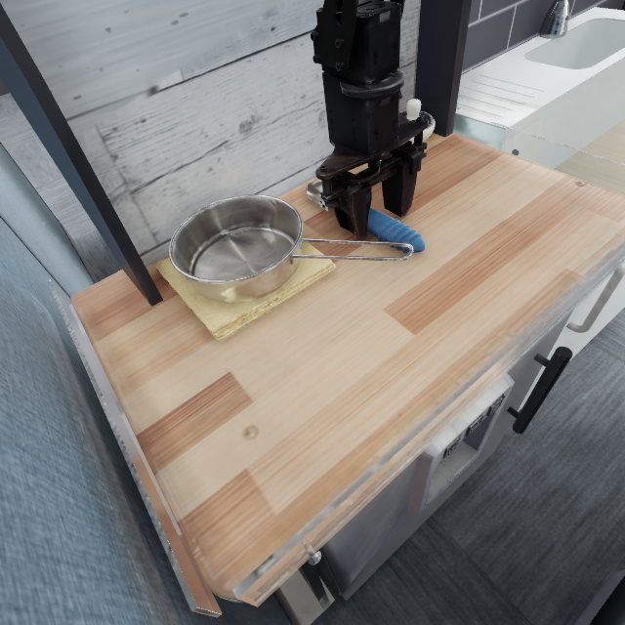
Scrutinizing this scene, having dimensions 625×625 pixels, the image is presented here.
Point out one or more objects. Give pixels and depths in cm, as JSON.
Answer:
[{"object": "silver metal vessel", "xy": [258, 260], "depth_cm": 31.8}, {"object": "yellow folded cloth", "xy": [229, 315], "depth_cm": 28.5}]

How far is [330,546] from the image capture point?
33.2 centimetres

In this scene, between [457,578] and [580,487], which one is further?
[580,487]

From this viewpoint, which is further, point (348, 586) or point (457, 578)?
point (457, 578)

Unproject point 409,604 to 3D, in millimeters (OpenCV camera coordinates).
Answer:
(144, 433, 597)

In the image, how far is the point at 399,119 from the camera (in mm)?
410

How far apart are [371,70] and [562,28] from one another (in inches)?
16.92

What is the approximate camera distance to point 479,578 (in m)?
0.607

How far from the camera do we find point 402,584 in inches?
24.17

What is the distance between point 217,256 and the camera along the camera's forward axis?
32.8cm

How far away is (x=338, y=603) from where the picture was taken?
0.609 metres

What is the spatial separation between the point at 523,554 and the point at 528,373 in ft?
1.147

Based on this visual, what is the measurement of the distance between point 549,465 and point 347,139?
0.685m

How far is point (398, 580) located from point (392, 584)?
1.2 cm

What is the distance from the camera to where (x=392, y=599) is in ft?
1.981

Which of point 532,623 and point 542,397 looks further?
point 532,623

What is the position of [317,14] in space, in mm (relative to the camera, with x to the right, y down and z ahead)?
(3, -179, 242)

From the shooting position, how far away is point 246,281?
271 mm
